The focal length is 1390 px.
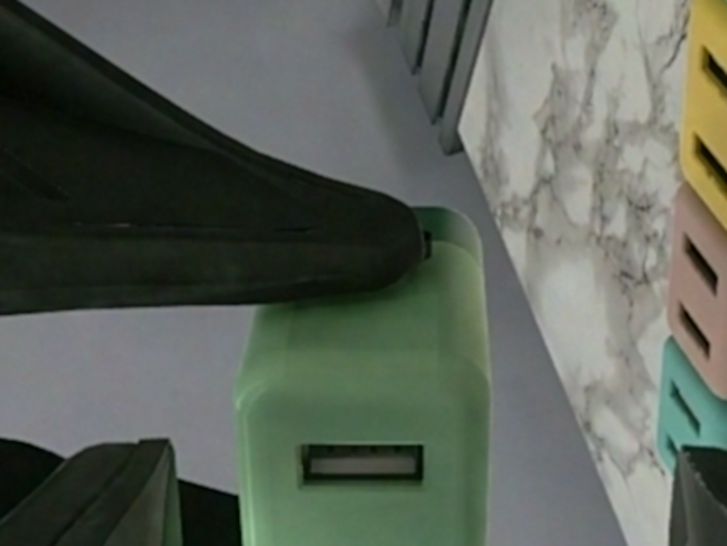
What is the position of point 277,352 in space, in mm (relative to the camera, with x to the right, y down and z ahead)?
(-9, 8, 141)

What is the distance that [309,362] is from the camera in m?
0.140

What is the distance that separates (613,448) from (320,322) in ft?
1.553

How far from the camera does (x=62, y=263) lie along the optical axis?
14.4 cm

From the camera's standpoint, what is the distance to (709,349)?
0.266m

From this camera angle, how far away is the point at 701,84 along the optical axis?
231 mm

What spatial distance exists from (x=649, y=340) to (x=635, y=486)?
9.8 cm

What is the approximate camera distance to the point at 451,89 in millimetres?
682

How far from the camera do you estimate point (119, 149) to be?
168 millimetres

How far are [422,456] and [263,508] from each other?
0.70 inches

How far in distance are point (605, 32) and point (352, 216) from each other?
0.333 metres

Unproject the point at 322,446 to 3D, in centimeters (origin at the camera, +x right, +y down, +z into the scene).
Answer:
(-0.4, 1.8, 14.7)

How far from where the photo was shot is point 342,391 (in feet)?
0.456

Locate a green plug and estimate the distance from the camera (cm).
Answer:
(406, 525), 14.5 cm

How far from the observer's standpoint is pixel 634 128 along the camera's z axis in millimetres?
468
